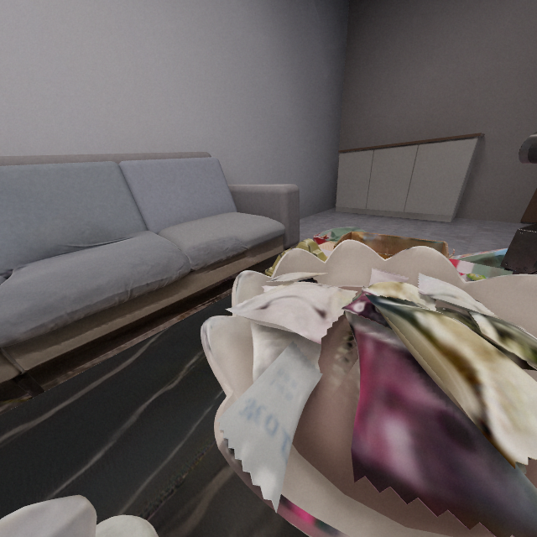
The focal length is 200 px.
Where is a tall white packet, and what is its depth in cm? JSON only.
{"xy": [267, 442], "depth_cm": 5.8}
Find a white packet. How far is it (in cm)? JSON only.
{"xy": [445, 289], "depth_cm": 13.8}
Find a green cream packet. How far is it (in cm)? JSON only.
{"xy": [521, 341], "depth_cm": 9.9}
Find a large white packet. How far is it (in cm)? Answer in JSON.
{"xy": [295, 312], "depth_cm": 11.2}
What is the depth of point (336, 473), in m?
0.080
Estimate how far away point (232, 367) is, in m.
0.117
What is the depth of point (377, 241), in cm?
59.9
